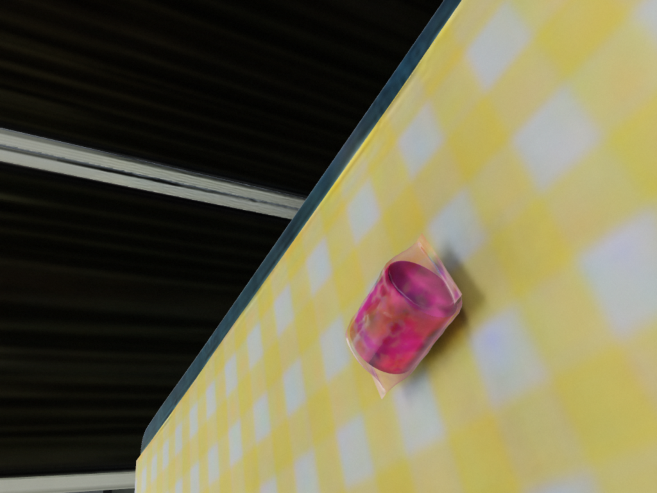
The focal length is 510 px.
- How far is the pink wrapped candy seen at (386, 346) from me, looking through this camera?
A) 196 mm
B) 98 mm
- A
- Estimate how far from the lens the surface at (541, 119) is.
A) 367 mm
B) 89 mm
C) 181 mm
D) 742 mm
- C
- how far away is the surface at (447, 461) from the camera in this shot
A) 195 mm
B) 97 mm
C) 49 mm
- A
- Give the 3D distance separating the surface at (101, 255) and the pink wrapped candy seen at (386, 346).
A) 784 mm
B) 429 mm
- A
- The surface at (167, 53) or the surface at (361, 424), farther from camera?
A) the surface at (361, 424)
B) the surface at (167, 53)
- B
